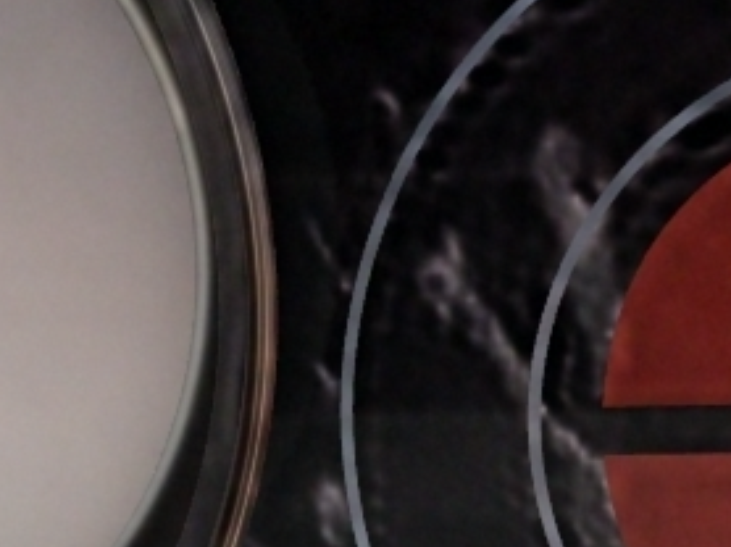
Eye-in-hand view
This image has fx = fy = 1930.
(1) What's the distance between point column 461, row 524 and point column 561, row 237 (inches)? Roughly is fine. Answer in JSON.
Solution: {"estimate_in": 1}
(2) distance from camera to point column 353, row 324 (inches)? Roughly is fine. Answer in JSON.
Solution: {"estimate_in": 6}
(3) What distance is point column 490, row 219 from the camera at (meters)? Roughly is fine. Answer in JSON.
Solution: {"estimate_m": 0.15}
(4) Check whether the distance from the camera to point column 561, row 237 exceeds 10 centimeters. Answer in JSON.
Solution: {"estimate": true}
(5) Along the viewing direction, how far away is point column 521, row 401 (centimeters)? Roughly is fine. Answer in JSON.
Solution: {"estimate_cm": 16}
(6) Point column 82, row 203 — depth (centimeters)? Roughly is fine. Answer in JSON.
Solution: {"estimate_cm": 15}
